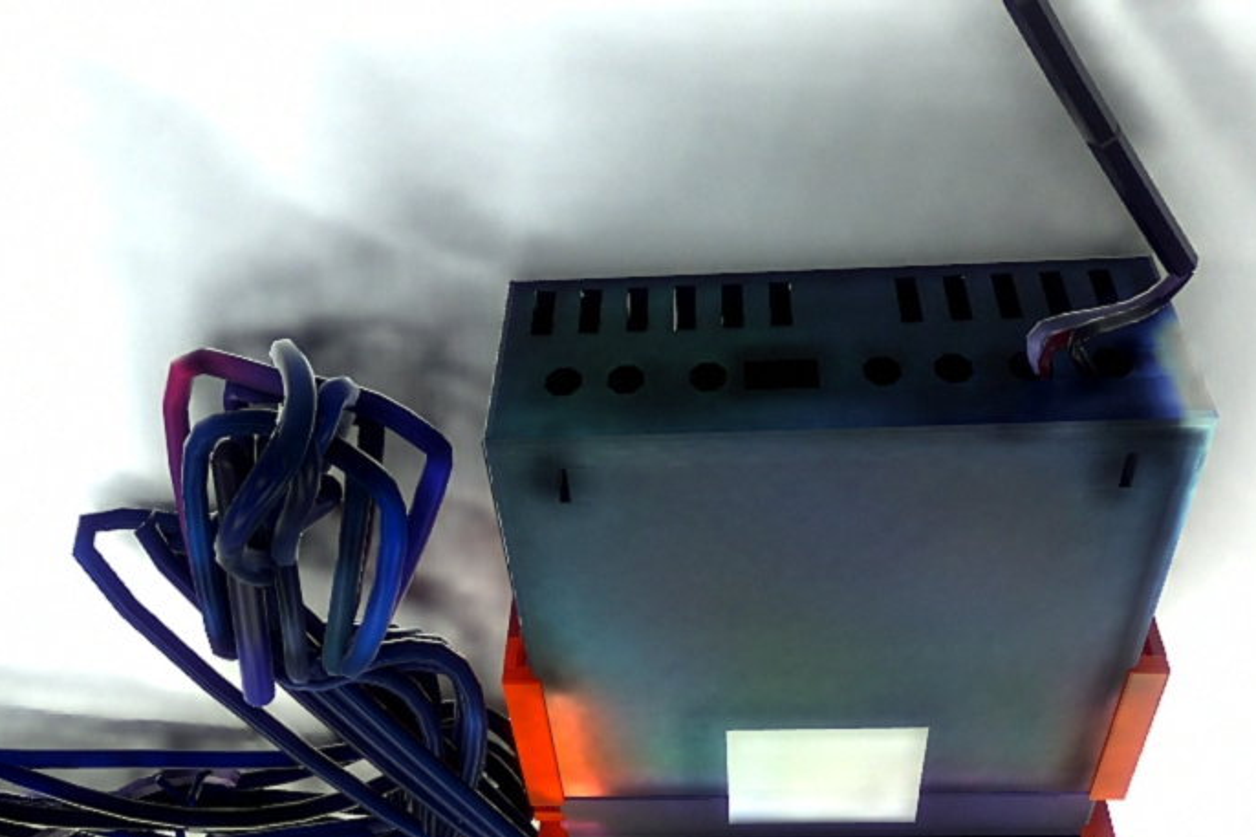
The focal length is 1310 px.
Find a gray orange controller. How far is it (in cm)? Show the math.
Position in the image: (951, 629)
Opposite edges: (511, 582), (1173, 556)
Size in the image = sqrt((1173 - 511)^2 + (582 - 556)^2) = 663 px
Physical size: about 7.2 cm
Depth = focal length * physical size / size in the image = 1310 * 7.2 / 663 = 14.2 cm
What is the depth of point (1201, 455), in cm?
13.0
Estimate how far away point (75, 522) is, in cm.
18.5
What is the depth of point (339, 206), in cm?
14.4
